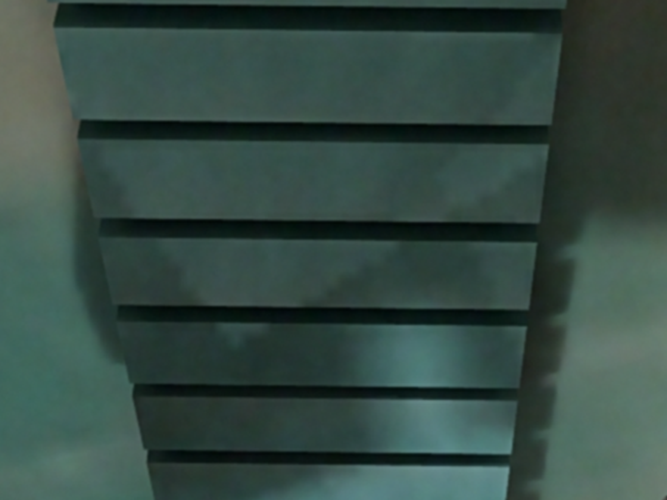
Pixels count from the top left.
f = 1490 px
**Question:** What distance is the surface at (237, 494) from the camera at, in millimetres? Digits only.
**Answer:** 112

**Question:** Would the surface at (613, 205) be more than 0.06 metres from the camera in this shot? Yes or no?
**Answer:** yes

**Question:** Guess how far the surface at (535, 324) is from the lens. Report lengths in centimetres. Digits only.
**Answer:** 12.2

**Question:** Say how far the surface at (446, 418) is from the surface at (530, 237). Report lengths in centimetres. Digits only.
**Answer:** 1.9

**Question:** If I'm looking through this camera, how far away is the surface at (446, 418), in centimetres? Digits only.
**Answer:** 10.4

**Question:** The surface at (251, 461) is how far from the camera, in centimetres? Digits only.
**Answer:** 10.9

